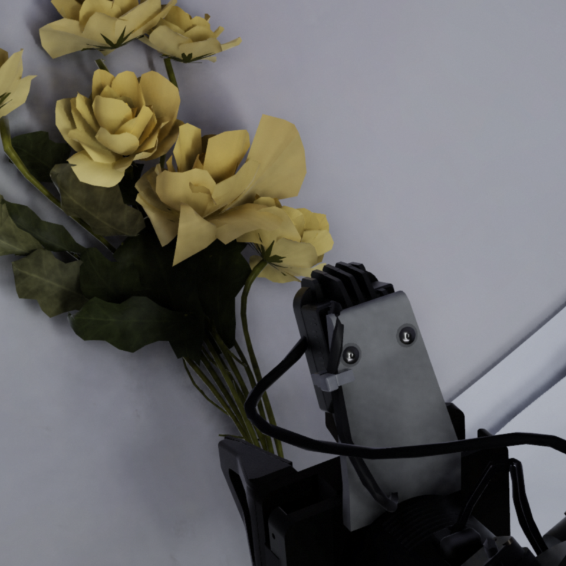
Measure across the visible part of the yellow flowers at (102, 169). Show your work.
Physical size ≈ 16.1 cm
Edges: (17, 293), (209, 16)
Size in the image = sqrt((209 - 17)^2 + (293 - 16)^2) = 337 px
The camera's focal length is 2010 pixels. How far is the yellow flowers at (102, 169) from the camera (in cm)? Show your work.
Distance = focal length * physical size / size in the image = 2010 * 16.1 / 337 = 96.0 cm
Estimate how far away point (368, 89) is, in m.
0.992
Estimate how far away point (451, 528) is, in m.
0.746
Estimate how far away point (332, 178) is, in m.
0.973
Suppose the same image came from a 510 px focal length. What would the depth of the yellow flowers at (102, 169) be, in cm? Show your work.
Distance = focal length * physical size / size in the image = 510 * 16.1 / 337 = 24.4 cm
